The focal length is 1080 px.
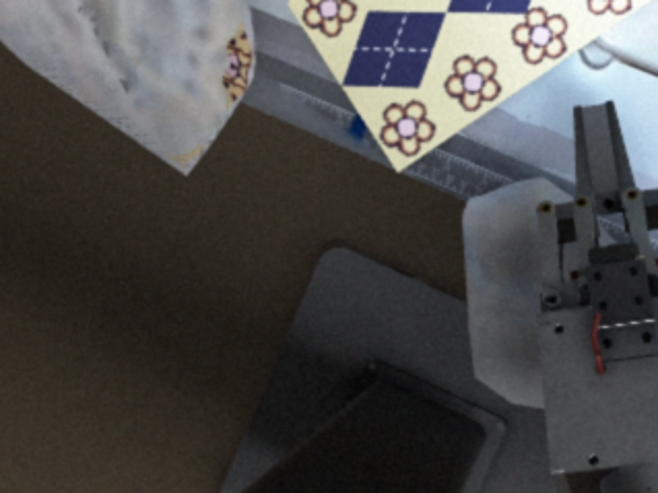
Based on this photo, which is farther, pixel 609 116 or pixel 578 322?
pixel 609 116

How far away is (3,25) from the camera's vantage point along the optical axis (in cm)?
71.9

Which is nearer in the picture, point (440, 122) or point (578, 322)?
point (578, 322)

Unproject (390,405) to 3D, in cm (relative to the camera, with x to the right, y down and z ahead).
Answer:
(7.3, 18.6, 127.2)

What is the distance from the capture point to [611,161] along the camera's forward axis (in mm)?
553

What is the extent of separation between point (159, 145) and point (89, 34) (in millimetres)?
107

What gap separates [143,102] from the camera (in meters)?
0.71

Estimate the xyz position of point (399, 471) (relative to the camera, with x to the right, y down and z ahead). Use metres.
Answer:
(0.069, 0.218, 1.055)

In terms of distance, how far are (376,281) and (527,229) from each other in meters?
0.74

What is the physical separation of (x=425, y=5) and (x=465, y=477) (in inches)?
24.89

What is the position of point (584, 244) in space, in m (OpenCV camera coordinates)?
(0.126, -0.001, 0.523)

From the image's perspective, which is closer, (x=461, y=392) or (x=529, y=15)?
(x=529, y=15)

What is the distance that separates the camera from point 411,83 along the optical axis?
2.191 ft

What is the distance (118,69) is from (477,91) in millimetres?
225

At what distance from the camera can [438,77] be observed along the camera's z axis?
2.177 feet

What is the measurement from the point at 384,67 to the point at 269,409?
0.84 metres

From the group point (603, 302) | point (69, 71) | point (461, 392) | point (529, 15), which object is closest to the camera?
point (603, 302)

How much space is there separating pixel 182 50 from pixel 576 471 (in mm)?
357

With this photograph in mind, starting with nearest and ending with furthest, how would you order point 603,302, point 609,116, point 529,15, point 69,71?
point 603,302 < point 609,116 < point 529,15 < point 69,71

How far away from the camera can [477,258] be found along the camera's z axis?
69.4 cm

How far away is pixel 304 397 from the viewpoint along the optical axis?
1.42 metres

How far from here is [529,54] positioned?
648 mm

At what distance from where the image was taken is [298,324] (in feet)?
4.66
